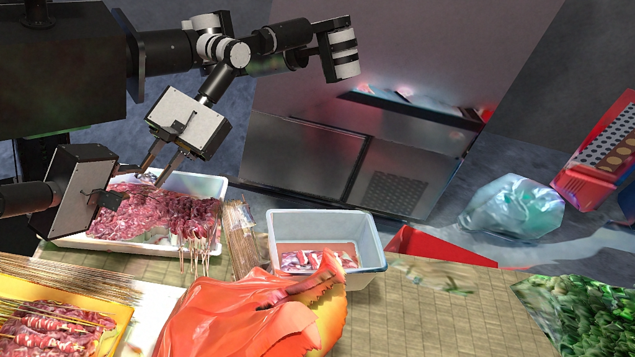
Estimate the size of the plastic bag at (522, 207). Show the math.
Actual size ~ 45.5 cm
Edge pixels: (471, 198), (562, 215)
Size in the image = sqrt((562 - 471)**2 + (215 - 198)**2) = 93 px
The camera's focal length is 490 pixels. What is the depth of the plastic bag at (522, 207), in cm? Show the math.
Depth = focal length * actual size / size in the image = 490 * 45.5 / 93 = 239.7 cm
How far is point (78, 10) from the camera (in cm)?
116.7
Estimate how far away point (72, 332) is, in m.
0.906
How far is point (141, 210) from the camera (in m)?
1.204
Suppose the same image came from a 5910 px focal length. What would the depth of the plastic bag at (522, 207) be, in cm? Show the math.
Depth = focal length * actual size / size in the image = 5910 * 45.5 / 93 = 2891.5 cm
